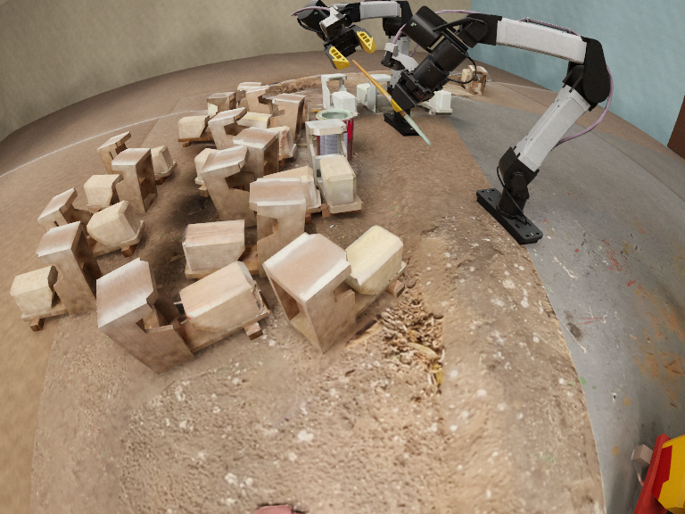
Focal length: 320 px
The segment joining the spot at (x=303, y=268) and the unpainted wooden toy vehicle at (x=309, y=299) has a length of 5 centimeters.
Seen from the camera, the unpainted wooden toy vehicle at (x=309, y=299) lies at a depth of 40 centimeters.
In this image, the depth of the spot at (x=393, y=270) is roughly 58 centimeters.
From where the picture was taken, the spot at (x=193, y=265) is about 58 centimeters away.
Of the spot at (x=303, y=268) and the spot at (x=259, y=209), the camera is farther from the spot at (x=259, y=209).
